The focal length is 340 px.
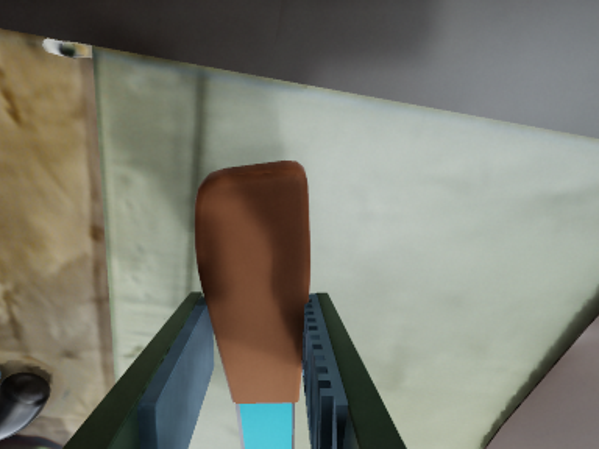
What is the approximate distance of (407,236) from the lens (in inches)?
5.65

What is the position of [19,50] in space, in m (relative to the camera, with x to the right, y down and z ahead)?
(-0.105, -0.065, 0.122)

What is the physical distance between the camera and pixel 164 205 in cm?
13.0

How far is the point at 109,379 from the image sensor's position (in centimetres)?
20.5

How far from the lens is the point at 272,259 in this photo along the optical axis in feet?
0.274

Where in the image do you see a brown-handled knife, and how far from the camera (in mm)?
[255,214], 77 mm

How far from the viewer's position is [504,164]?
0.131 meters

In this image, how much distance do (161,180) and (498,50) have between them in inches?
4.75

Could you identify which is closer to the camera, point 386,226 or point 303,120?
point 303,120

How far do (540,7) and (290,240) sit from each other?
0.339 feet

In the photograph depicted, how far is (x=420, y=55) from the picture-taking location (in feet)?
0.359

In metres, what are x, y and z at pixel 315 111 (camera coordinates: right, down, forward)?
(0.005, -0.039, 0.118)

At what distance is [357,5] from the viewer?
10.2cm

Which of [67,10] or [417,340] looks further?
[417,340]

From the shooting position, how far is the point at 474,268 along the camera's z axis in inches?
6.04

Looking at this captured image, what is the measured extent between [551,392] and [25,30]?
27.4cm

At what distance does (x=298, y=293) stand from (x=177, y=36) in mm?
85

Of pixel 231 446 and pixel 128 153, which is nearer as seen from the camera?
pixel 128 153
